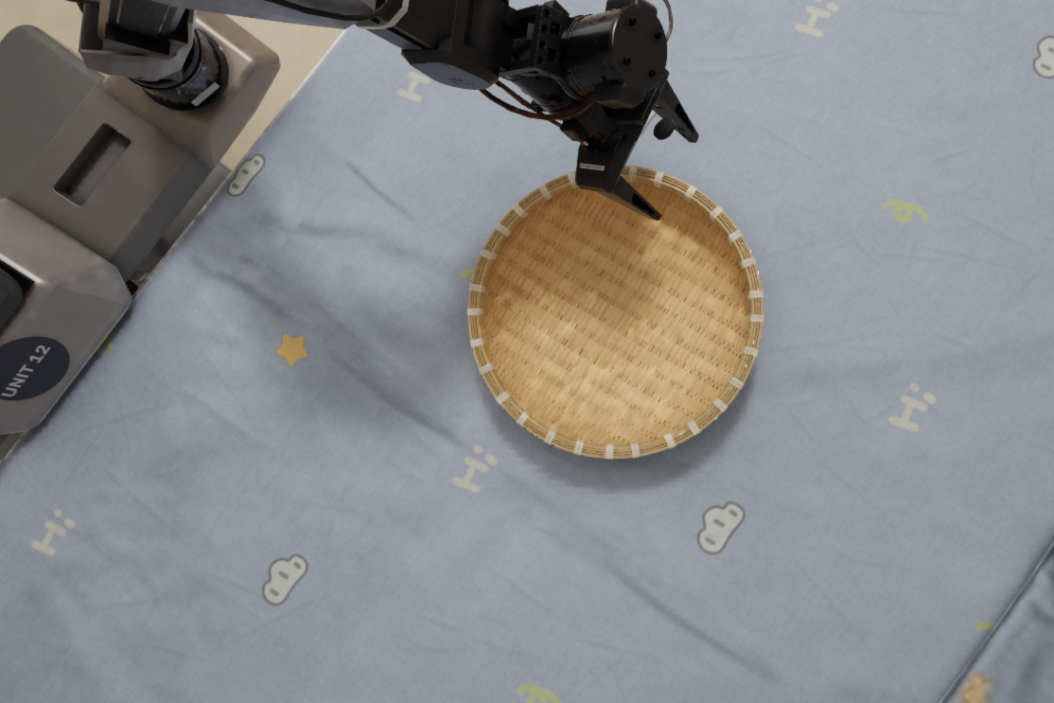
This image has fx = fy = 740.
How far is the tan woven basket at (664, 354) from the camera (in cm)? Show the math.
True size ≈ 28.2 cm
Edges: (468, 328), (763, 297)
Apparent size = √((763 - 468)² + (328 - 297)²) = 297 px
Depth = focal length × true size / apparent size = 740 × 28.2 / 297 = 70.3 cm
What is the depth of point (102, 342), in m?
0.836
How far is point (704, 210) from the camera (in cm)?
70.9
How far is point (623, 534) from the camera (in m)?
0.748
